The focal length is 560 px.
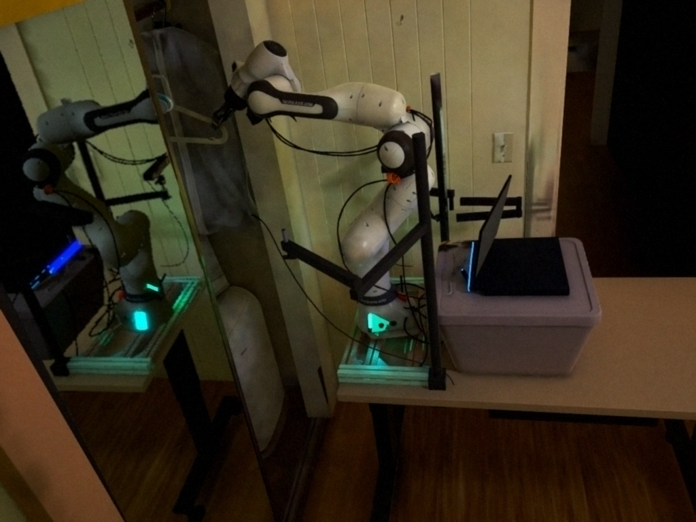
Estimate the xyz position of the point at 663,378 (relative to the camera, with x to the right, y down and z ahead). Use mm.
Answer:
(863, 322, 1543)

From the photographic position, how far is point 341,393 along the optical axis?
167.7cm

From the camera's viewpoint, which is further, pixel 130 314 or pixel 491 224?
pixel 491 224

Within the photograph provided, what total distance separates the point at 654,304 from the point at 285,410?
1.718m

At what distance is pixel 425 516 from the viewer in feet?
7.240

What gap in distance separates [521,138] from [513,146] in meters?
0.037

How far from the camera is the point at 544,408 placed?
5.044 feet

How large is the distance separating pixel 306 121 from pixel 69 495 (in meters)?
1.504

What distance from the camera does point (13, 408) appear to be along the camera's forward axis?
0.831 meters

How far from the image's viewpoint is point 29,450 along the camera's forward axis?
85.9 centimetres

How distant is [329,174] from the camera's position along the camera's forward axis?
7.230 ft

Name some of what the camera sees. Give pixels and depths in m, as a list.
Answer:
- laptop (495, 264): 1.654 m

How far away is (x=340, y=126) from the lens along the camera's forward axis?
6.844ft

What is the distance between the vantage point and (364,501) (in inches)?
90.57

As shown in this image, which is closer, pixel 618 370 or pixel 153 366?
pixel 153 366

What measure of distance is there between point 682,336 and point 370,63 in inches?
51.65

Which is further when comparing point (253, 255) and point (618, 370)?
point (253, 255)

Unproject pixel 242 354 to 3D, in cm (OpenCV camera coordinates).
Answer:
(-43.0, 38.0, 229.8)
